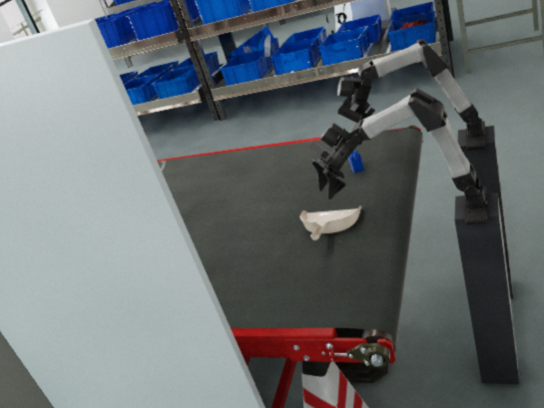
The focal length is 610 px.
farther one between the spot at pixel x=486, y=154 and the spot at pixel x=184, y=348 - The spot at pixel x=486, y=154.
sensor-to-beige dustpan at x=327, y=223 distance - 7.6ft.
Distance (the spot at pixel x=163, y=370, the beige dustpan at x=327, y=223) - 2.6ft.
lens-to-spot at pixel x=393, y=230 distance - 7.4ft.
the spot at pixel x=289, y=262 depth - 7.4ft.
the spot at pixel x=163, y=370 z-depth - 6.9ft.
